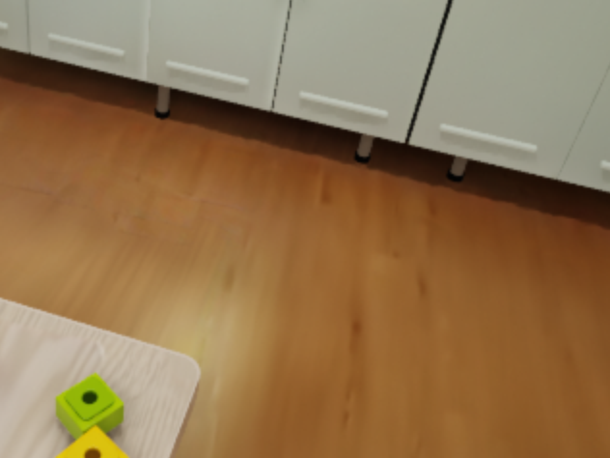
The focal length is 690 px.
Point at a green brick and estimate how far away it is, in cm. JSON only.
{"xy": [91, 402], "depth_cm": 44.1}
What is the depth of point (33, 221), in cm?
173.3
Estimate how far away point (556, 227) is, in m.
1.93
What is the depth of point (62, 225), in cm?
173.2
